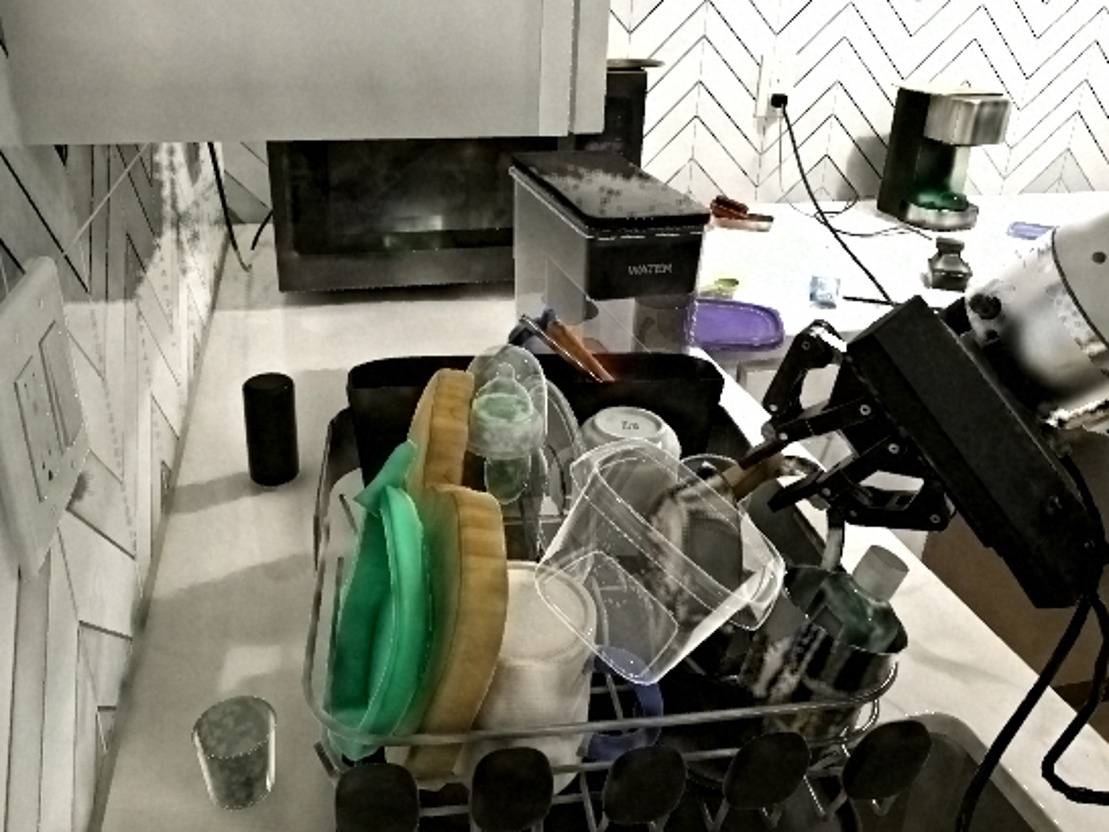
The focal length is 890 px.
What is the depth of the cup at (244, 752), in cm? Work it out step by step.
Real span: about 4.3 cm
Edges: (197, 752), (274, 752)
Apparent span = 274 - 197 = 77 px
Distance from the camera = focal length * real span / apparent span = 890 * 4.3 / 77 = 49.7 cm
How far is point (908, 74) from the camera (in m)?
1.86
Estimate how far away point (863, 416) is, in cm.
49.3
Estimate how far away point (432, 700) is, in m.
0.42
